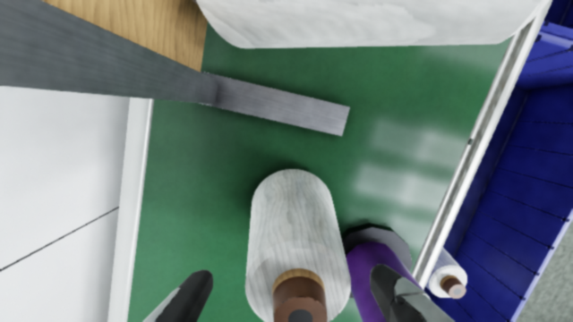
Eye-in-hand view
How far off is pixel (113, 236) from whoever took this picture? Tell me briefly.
From the lens, pixel (113, 236) is about 35.4 cm away.
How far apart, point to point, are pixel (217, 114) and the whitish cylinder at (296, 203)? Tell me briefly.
Measured in 3D, the distance from pixel (217, 114) to the whitish cylinder at (296, 203) is 11.7 cm.
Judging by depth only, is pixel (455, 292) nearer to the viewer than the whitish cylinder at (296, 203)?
no
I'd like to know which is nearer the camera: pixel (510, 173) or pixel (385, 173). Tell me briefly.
Pixel (510, 173) and pixel (385, 173) differ in depth, and the closer of them is pixel (385, 173).
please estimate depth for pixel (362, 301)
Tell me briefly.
The depth of pixel (362, 301) is 18.2 cm.
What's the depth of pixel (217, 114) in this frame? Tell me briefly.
In this image, the depth of pixel (217, 114) is roughly 21.0 cm.
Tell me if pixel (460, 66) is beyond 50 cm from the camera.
no
